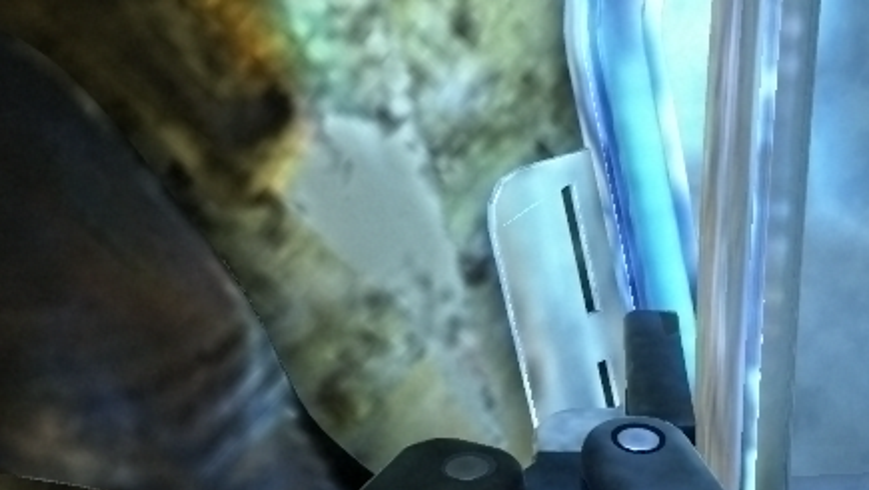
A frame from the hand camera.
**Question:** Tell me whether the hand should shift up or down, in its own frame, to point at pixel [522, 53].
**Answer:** up

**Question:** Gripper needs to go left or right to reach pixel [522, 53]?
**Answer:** left

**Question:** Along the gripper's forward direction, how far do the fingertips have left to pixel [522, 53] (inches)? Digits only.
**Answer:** 2.9

